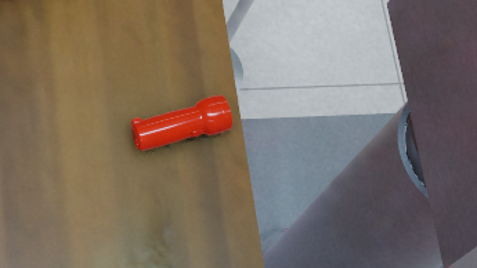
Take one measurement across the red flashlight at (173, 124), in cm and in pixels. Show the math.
Actual size: about 12.2 cm
Opposite edges: (132, 135), (230, 111)
Size in the image = sqrt((230 - 132)^2 + (135 - 111)^2) = 101 px
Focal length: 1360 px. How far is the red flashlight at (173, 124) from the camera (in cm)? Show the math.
Distance = focal length * actual size / size in the image = 1360 * 12.2 / 101 = 164.3 cm
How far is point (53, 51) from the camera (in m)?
1.683
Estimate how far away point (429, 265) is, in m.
1.524
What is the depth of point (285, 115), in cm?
252.0
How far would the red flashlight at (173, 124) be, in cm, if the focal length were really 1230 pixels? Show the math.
Distance = focal length * actual size / size in the image = 1230 * 12.2 / 101 = 148.6 cm
